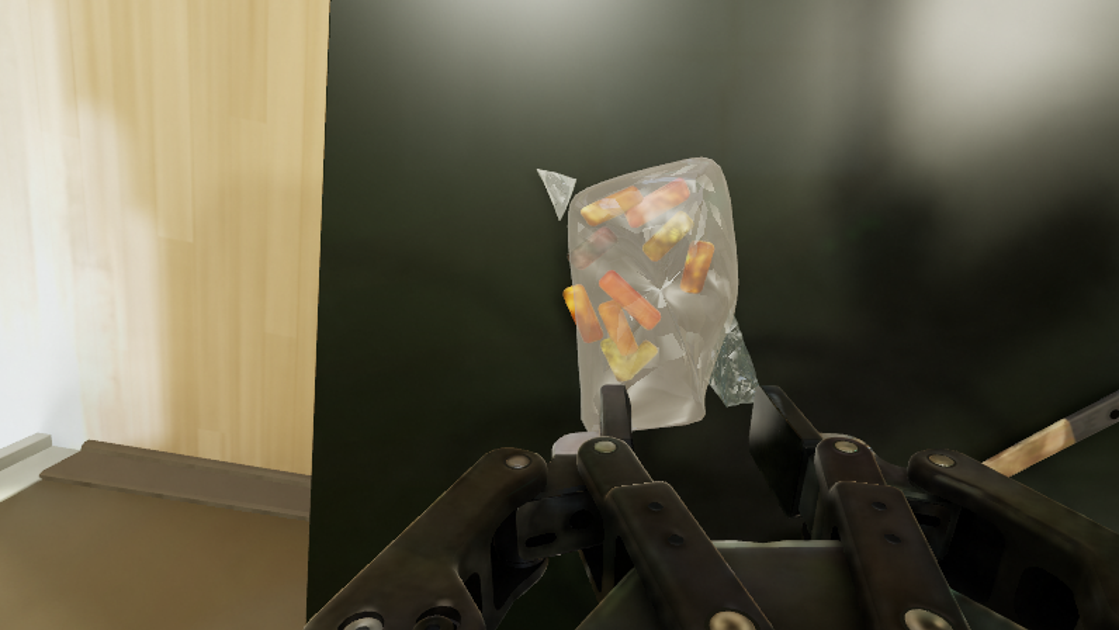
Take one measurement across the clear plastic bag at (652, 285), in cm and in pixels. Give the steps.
True size: about 13.2 cm
Edge pixels: (635, 171), (673, 425)
Apparent size = sqrt((673 - 635)^2 + (425 - 171)^2) = 257 px
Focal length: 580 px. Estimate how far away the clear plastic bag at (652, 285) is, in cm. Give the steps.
Depth = focal length * true size / apparent size = 580 * 13.2 / 257 = 29.8 cm
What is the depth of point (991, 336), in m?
0.324
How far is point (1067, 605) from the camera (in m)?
0.110
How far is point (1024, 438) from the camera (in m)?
0.345
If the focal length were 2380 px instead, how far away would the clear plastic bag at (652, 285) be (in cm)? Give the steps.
Depth = focal length * true size / apparent size = 2380 * 13.2 / 257 = 122.2 cm
